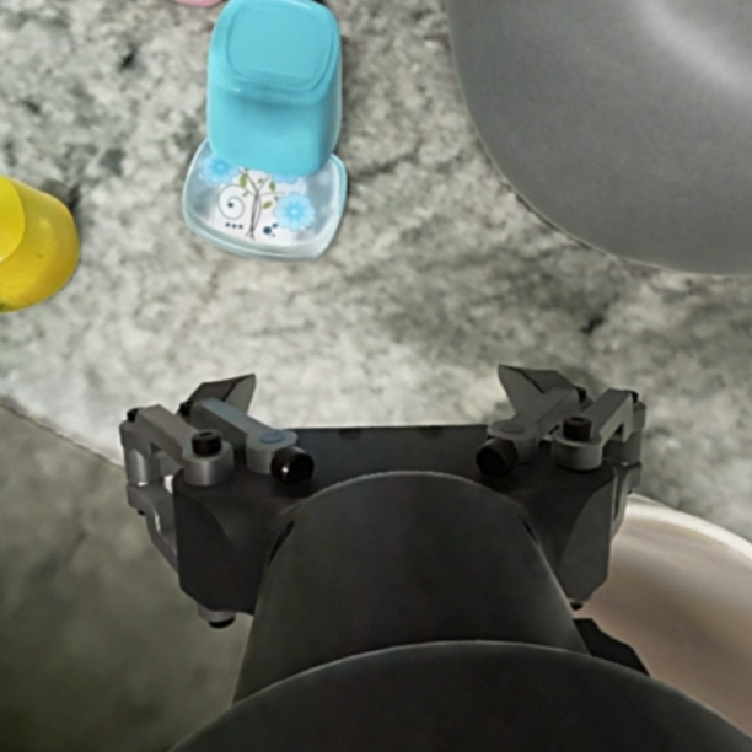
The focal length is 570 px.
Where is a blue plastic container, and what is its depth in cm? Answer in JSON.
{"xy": [268, 53], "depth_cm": 43.6}
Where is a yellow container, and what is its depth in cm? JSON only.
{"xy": [4, 257], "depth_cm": 40.1}
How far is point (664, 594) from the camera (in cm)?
33.7
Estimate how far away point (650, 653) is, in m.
0.366
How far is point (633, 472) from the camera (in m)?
0.155
